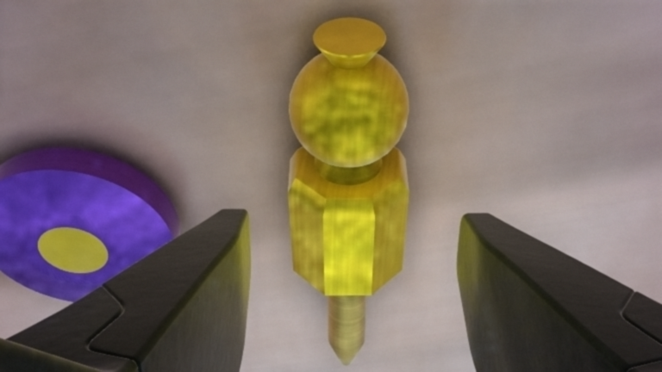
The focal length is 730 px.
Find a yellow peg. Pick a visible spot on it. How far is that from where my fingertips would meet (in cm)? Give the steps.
Where the fingertips would meet: pixel (354, 249), depth ≈ 11.4 cm
Yellow peg: pixel (362, 171), depth ≈ 11.9 cm
Forward = object depth − fingertip depth = 11.9 − 11.4 = 0.5 cm
Right of the fingertips ≈ 0.1 cm
Down from the fingertips ≈ -1.2 cm
Distance = √(forward² + right² + down²) = √(0.5² + 0.1² + (-1.2)²) = 1.3 cm
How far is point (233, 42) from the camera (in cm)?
11.9
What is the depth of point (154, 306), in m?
0.07
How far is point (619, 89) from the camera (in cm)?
12.6
